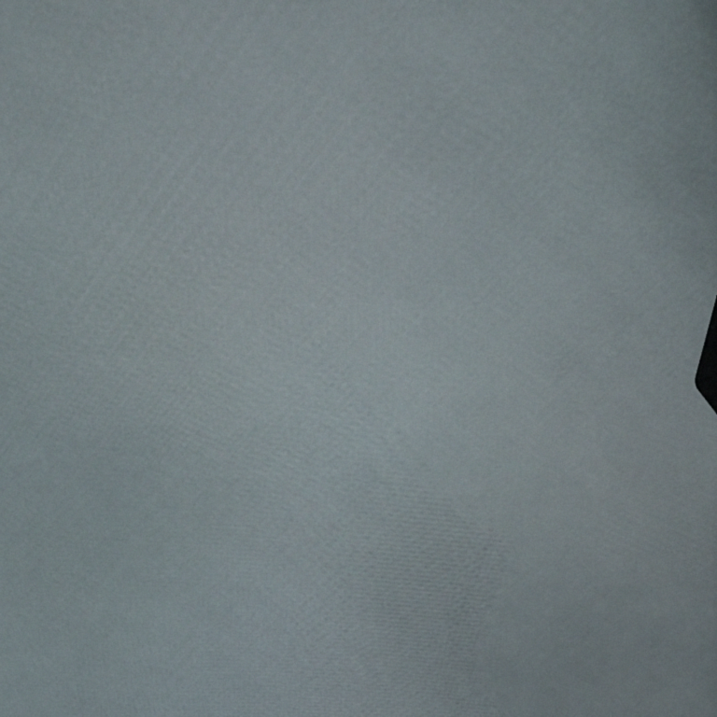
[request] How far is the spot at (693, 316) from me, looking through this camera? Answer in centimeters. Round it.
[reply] 23 centimeters
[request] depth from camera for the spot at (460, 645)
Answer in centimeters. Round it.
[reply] 29 centimeters
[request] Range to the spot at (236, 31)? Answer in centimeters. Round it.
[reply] 20 centimeters
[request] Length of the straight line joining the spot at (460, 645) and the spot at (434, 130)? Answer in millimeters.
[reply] 178 millimeters
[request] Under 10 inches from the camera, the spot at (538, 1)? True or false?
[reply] true
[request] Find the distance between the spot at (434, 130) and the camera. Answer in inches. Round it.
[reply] 8 inches
